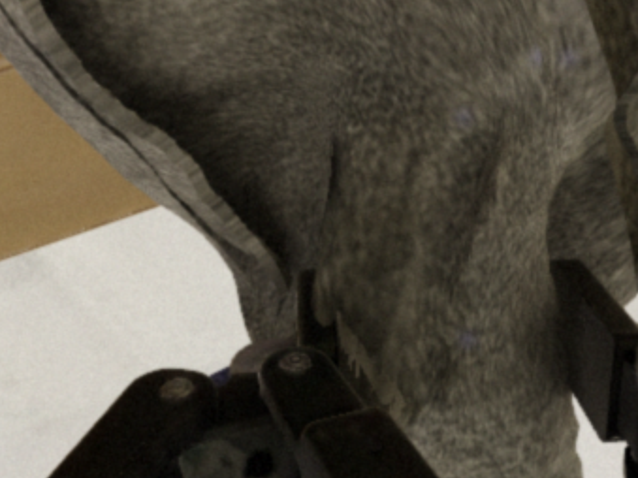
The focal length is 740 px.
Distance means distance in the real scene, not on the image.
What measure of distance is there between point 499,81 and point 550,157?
0.016 metres

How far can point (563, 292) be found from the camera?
0.154 m

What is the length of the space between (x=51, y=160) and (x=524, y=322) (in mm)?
239

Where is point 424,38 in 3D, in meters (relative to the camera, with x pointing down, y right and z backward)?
(-0.037, 0.019, -0.135)

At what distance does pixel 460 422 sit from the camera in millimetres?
145

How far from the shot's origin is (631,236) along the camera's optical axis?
0.756ft

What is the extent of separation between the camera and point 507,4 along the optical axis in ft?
0.421

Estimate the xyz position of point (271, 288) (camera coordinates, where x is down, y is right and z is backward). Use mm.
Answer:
(13, -12, -192)

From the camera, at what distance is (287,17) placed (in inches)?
5.74

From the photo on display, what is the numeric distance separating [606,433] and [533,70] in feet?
0.216

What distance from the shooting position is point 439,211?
13.9 cm

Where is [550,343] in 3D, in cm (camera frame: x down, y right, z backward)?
(2.1, 4.6, -14.8)

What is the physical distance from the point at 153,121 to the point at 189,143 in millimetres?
11

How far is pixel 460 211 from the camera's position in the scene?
137 millimetres

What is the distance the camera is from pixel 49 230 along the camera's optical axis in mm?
345

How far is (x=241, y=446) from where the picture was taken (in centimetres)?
11.5

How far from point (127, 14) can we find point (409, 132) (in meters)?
0.058
